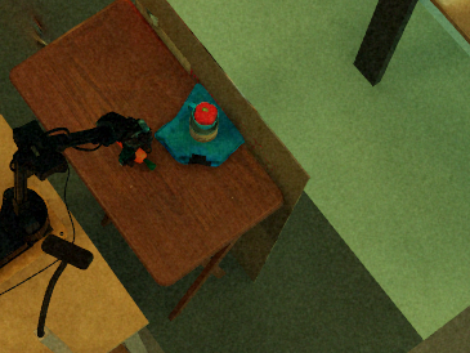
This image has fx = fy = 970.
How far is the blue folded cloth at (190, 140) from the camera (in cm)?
216.8
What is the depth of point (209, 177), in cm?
211.9
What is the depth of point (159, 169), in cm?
213.1
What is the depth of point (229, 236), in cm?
207.8
